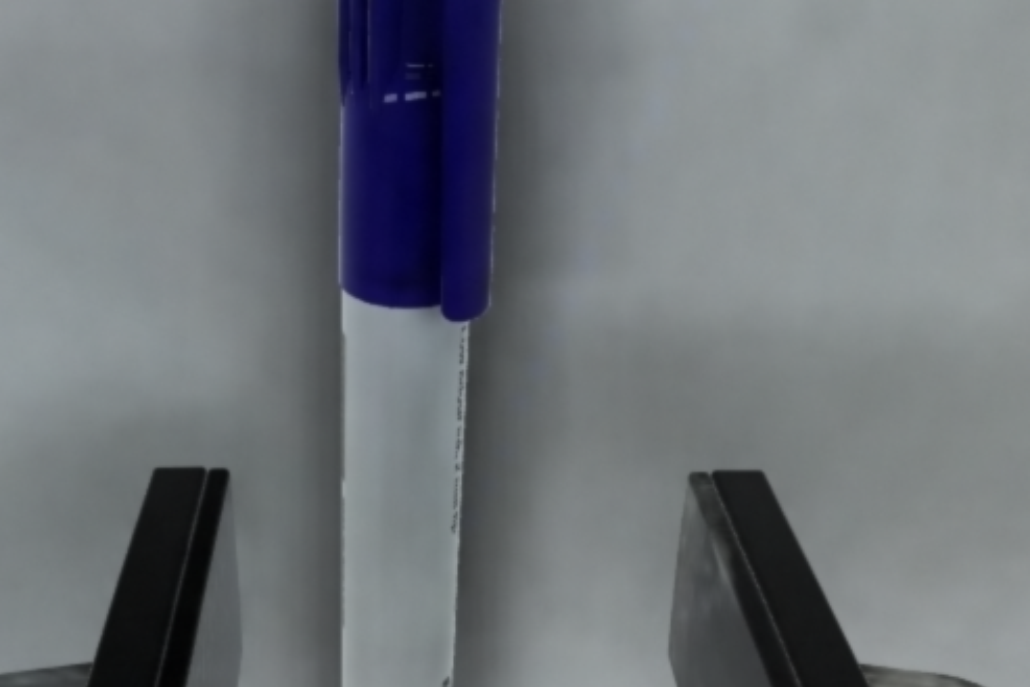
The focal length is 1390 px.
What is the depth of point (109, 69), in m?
0.162
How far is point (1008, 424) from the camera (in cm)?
18.0
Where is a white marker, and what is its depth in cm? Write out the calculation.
Location: (385, 523)
Edges: (343, 601), (455, 601)
Size in pixels = 455 − 343 = 112 px
Actual size ≈ 1.4 cm
Depth = focal length × actual size ÷ size in pixels = 1390 × 1.4 ÷ 112 = 17.4 cm
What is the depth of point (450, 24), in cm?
13.9
